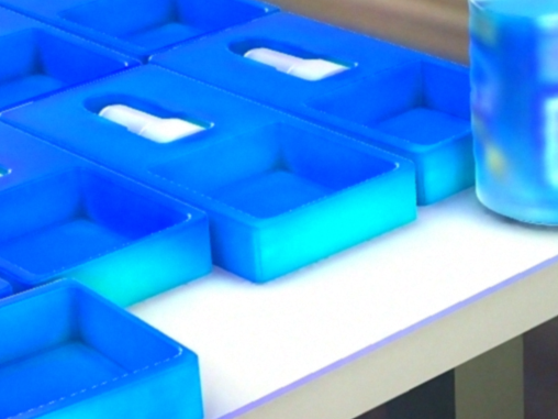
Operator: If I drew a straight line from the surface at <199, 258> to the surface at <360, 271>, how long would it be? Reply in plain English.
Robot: Just about 0.058 m.
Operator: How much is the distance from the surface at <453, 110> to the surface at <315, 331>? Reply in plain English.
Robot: I'd say 0.196 m.
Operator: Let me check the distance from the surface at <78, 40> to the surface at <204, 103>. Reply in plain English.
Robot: Estimated: 0.101 m.
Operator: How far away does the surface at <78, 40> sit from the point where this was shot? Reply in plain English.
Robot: I'd estimate 1.011 m.
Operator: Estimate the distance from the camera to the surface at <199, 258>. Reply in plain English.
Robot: I'd estimate 0.835 m.
